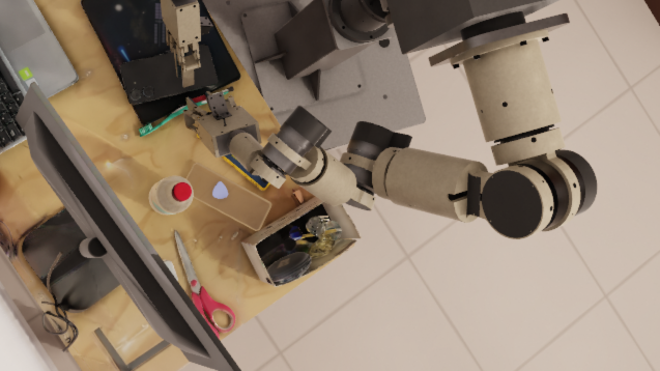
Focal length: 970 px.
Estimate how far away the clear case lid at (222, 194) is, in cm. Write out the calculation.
True size ≈ 17.0 cm
Edge pixels: (187, 175), (266, 218)
Apparent size = √((266 − 187)² + (218 − 175)²) = 90 px
Distance from the camera = focal length × true size / apparent size = 970 × 17.0 / 90 = 183.2 cm
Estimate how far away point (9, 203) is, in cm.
172.9
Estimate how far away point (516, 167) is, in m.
1.45
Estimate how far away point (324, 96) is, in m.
2.37
